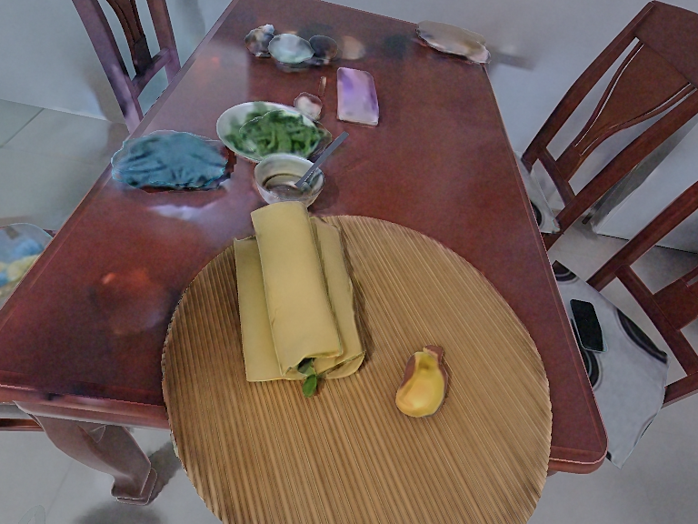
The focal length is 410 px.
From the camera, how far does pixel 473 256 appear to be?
70.0 cm

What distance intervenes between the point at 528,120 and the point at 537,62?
0.796ft

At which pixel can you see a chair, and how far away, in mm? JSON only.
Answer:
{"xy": [688, 45], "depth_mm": 1000}

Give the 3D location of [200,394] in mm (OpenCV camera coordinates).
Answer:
(-163, 145, 453)

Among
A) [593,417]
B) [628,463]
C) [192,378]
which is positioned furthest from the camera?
[628,463]

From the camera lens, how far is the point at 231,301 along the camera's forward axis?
0.54 metres

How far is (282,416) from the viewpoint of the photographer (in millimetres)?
455

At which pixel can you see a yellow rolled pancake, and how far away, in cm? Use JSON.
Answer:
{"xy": [295, 332], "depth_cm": 46.6}

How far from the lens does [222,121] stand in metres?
0.76

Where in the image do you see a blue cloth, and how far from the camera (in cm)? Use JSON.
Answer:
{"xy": [143, 158], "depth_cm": 65.5}

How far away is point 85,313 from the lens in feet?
1.66

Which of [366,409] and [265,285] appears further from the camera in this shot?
[265,285]

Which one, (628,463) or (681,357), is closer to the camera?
(681,357)

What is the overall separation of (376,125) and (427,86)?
0.28 meters

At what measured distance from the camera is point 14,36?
1.64 meters

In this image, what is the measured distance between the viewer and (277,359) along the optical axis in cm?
47.6

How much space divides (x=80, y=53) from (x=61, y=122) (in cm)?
33.3

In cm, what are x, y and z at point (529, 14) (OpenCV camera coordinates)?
(63.4, -87.0, 144.0)

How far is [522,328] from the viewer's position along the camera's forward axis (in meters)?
0.60

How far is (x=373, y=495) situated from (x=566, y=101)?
1.32 metres
